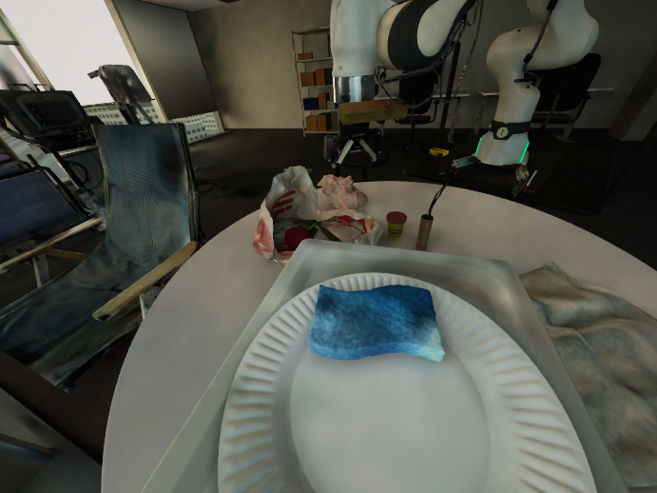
I'm trying to figure out if the spot at pixel (x=178, y=369) or the crumpled bag seen at (x=336, y=190) is closer to the camera. Which? Tell me briefly. -> The spot at pixel (x=178, y=369), by the look of it.
I'm trying to figure out if the spot at pixel (x=62, y=356) or the metal cylinder seen at (x=424, y=234) is closer to the camera. Which? Tell me briefly. -> The metal cylinder seen at (x=424, y=234), by the look of it.
I'm trying to figure out if the spot at pixel (x=114, y=368) or the spot at pixel (x=157, y=146) is closer to the camera. Which? Tell me briefly. -> The spot at pixel (x=157, y=146), by the look of it.
